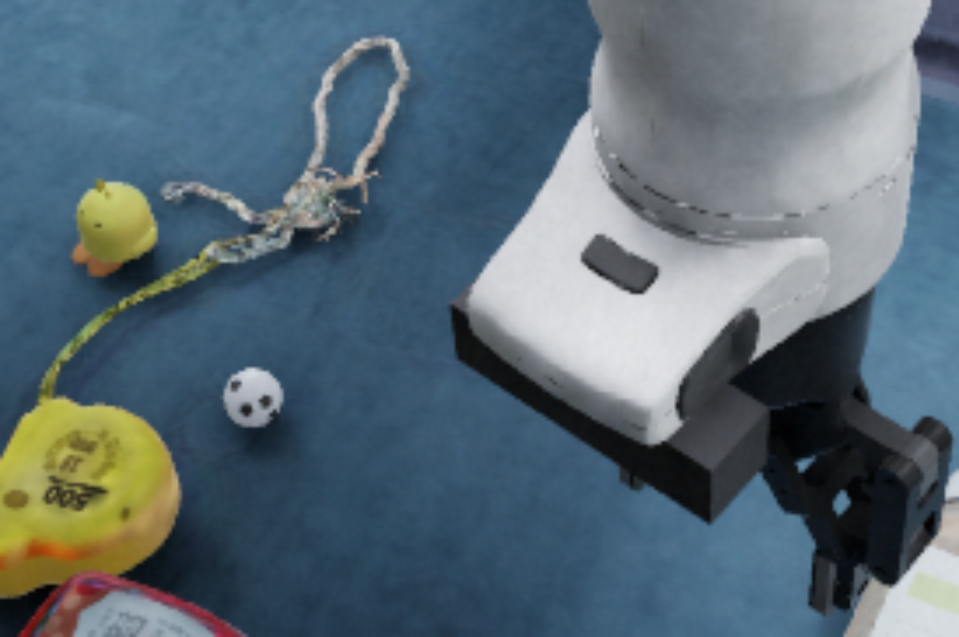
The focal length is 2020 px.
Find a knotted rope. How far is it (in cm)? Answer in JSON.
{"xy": [306, 215], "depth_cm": 88.1}
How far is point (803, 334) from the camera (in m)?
0.562
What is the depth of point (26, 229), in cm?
88.9
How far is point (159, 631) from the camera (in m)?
0.699
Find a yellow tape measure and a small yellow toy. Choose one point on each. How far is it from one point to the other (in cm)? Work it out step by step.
Yellow tape measure: pixel (82, 463), depth: about 76.1 cm
Small yellow toy: pixel (103, 215), depth: about 85.5 cm
Gap across the image: about 9.3 cm
Depth gap = 85.5 - 76.1 = 9.4 cm
Total distance = sqrt(gap across the image^2 + depth gap^2) = sqrt(9.3^2 + 9.4^2) = 13.2 cm
